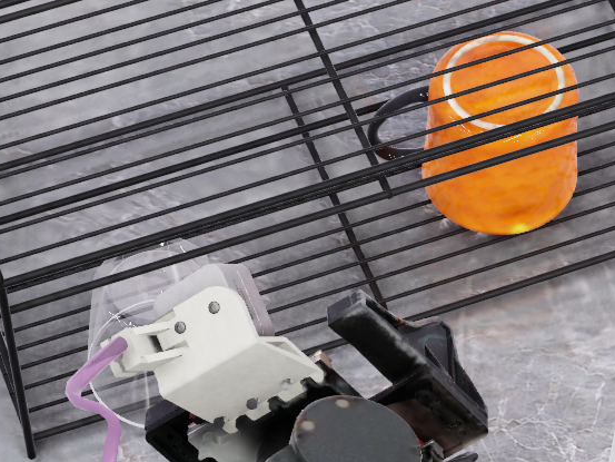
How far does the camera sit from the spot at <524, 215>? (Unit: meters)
about 1.62 m
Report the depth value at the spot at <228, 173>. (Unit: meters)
about 1.69 m
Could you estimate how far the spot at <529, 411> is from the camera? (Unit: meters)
about 1.59 m
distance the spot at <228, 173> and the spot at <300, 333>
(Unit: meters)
about 0.12 m
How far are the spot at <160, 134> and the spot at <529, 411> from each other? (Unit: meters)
about 0.29 m
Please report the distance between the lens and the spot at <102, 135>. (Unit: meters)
about 1.69 m
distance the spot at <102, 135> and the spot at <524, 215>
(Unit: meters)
about 0.26 m
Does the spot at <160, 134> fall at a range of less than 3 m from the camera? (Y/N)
Y
